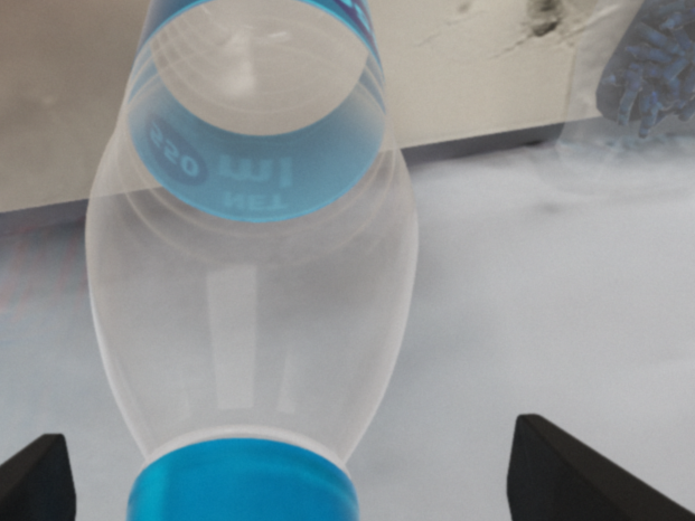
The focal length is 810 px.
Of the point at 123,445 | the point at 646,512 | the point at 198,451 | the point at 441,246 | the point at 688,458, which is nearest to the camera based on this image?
the point at 646,512

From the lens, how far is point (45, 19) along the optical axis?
11.08 inches

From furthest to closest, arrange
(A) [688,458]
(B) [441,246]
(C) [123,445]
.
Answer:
(B) [441,246] → (C) [123,445] → (A) [688,458]

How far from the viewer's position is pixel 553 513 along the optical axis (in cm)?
9.7

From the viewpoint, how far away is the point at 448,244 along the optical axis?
0.310 m

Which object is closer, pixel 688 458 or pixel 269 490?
pixel 269 490

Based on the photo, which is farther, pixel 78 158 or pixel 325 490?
pixel 78 158

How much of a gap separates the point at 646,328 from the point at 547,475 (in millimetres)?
179

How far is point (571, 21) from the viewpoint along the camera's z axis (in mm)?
299

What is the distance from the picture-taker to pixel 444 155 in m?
0.355

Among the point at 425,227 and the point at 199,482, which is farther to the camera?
the point at 425,227

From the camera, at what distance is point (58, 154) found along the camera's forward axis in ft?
1.040

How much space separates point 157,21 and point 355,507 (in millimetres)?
122

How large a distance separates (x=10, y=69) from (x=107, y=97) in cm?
3.6

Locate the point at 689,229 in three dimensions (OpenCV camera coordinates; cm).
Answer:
(12.0, -1.1, 29.6)

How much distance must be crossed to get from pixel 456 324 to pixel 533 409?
43 mm

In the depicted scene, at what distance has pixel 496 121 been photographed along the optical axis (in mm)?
323

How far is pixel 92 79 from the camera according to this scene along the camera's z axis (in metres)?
0.298

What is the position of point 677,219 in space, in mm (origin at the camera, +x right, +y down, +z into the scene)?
(117, -14, 301)

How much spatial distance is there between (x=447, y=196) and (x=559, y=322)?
8.2cm

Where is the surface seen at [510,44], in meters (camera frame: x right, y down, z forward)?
(0.059, -0.079, 0.303)

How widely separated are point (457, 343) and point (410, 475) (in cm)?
5.3

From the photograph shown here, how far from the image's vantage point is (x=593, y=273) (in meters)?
0.286
